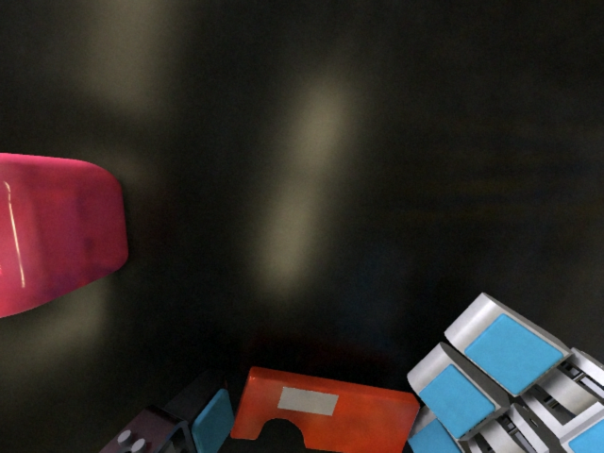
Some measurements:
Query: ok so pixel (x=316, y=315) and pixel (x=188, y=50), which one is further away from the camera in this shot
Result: Pixel (x=316, y=315).
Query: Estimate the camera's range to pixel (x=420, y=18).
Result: Approximately 100 mm.
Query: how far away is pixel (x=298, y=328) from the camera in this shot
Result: Approximately 124 mm.
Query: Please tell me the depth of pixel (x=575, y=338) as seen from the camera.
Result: Approximately 137 mm.
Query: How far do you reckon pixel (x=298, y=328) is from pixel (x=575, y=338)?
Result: Approximately 172 mm.
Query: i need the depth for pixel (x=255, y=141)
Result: Approximately 105 mm.
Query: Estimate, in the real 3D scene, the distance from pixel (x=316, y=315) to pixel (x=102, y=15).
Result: Approximately 168 mm.
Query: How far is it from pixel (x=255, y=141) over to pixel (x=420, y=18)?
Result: Approximately 93 mm.
